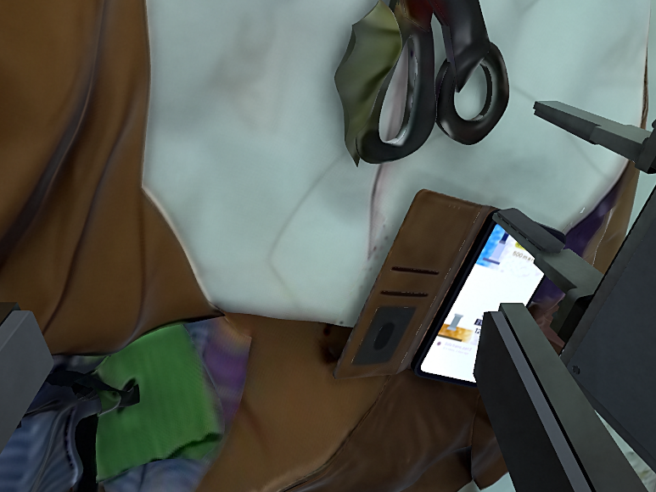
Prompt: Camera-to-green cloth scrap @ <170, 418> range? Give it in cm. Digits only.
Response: 30.8

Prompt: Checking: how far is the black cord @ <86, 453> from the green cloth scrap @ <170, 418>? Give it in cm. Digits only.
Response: 5.2

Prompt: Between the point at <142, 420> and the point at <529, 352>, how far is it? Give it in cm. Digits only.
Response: 29.1

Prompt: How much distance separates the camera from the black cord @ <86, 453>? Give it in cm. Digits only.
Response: 27.5

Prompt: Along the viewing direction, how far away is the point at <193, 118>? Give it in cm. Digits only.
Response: 26.2

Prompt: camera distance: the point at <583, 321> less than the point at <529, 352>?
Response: No

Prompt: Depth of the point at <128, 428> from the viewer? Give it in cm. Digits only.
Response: 29.7

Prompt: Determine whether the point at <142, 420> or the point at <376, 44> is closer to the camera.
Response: point at <376, 44>

